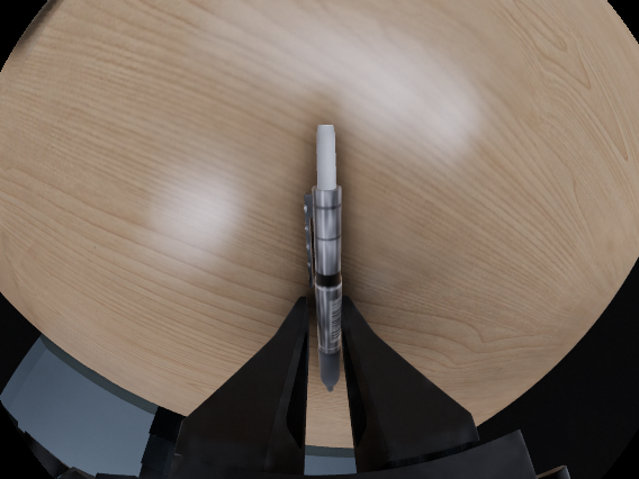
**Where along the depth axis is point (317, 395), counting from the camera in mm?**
Approx. 153mm

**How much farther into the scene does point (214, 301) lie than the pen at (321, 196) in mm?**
Approx. 34mm

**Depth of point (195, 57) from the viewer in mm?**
Approx. 62mm

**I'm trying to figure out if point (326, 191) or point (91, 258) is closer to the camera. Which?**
Point (326, 191)

